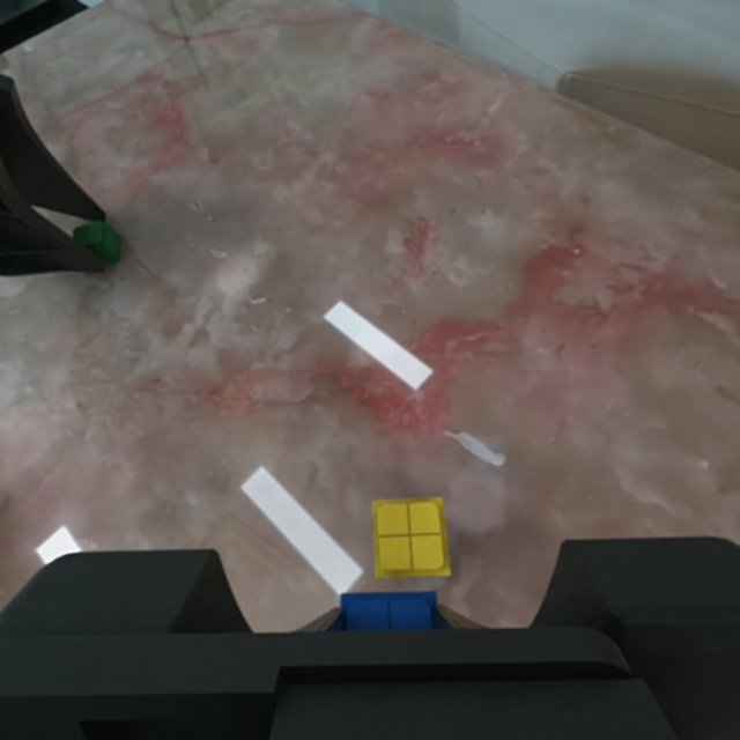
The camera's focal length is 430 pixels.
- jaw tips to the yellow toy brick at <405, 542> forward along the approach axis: 3.9 centimetres
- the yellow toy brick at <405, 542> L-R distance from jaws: Right: 0.9 centimetres
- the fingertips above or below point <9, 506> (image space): Below
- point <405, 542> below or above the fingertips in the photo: Above
